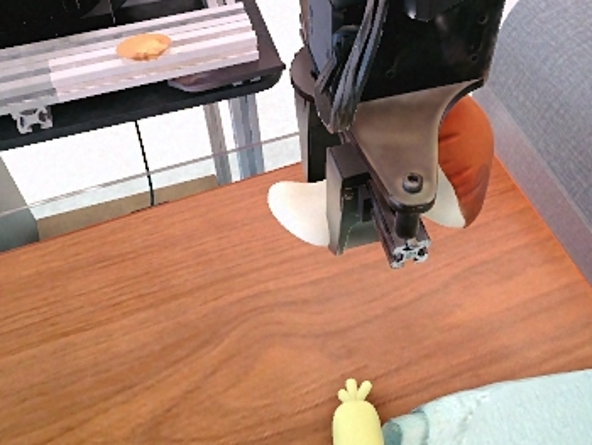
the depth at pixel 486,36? 184 mm
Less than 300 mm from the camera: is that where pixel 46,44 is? no
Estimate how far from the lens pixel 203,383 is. 340 mm
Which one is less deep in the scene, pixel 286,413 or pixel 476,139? pixel 476,139
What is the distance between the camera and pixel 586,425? 310 mm
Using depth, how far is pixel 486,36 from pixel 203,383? 217 mm
